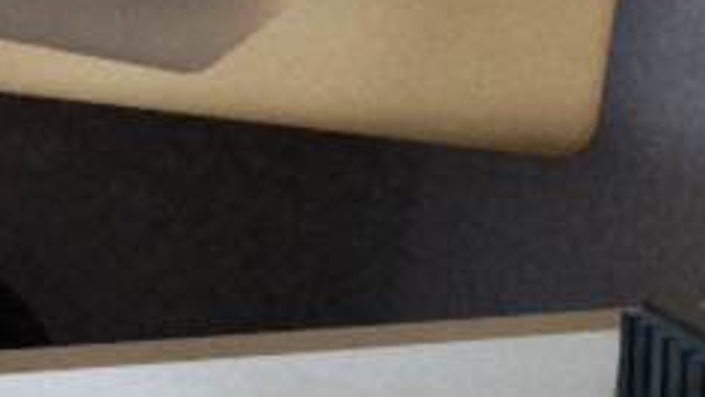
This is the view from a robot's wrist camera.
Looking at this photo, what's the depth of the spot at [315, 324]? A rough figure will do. 109 cm
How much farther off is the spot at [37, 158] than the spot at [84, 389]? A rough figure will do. 68 cm
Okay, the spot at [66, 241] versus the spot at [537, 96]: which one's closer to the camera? The spot at [537, 96]
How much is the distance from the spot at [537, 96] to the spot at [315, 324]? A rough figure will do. 50 cm
